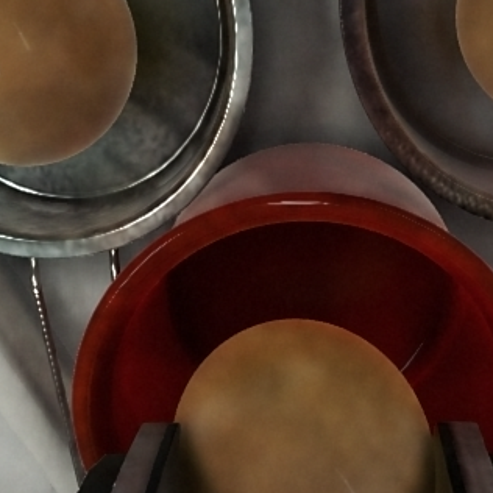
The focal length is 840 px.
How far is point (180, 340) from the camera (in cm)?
23.6
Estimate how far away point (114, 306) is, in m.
0.151
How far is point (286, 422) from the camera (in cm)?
12.2
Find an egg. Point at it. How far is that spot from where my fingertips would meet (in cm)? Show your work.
Where the fingertips would meet: pixel (307, 466), depth ≈ 14.6 cm
Egg: pixel (340, 456), depth ≈ 11.9 cm
Ahead = object depth - fingertip depth = 11.9 - 14.6 = -2.7 cm
Right of the fingertips ≈ 0.5 cm
Down from the fingertips ≈ -0.5 cm
Straight-line distance = √(ahead² + right² + down²) = √((-2.7)² + 0.5² + (-0.5)²) = 2.8 cm
